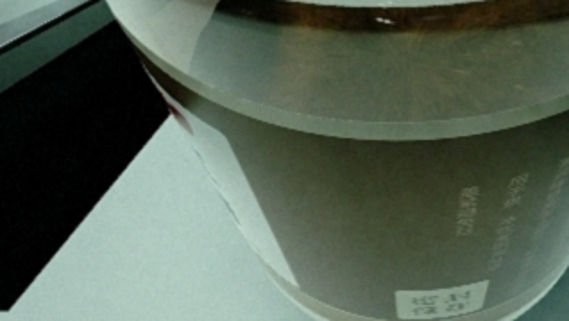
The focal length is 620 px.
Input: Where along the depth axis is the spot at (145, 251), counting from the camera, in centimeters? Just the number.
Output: 18.9
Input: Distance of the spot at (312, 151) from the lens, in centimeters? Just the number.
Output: 6.6
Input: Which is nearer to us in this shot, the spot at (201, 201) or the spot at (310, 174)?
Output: spot at (310, 174)
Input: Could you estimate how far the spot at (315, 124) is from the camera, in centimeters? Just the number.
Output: 6.1
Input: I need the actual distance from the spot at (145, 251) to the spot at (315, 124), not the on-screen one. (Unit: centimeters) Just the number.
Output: 13.8
